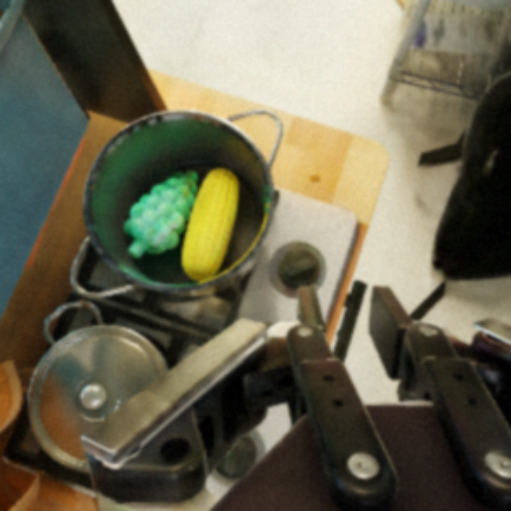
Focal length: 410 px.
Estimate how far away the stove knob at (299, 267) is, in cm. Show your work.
Real span ≈ 3.5 cm
Edges: (278, 275), (318, 262)
Span in pixels = √((318 − 278)² + (275 − 262)²) = 42 px
Depth = focal length × real span ÷ span in pixels = 410 × 3.5 ÷ 42 = 34.2 cm
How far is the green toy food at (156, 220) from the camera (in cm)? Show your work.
Real span ≈ 7.3 cm
Edges: (141, 255), (177, 173)
Span in pixels = √((177 − 141)² + (255 − 173)²) = 90 px
Depth = focal length × real span ÷ span in pixels = 410 × 7.3 ÷ 90 = 33.3 cm
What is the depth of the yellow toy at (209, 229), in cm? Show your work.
Real span ≈ 8.9 cm
Edges: (195, 280), (226, 169)
Span in pixels = √((226 − 195)² + (280 − 169)²) = 115 px
Depth = focal length × real span ÷ span in pixels = 410 × 8.9 ÷ 115 = 31.7 cm
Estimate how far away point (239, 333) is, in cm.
11.9
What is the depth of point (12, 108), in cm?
25.3
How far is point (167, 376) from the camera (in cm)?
10.0
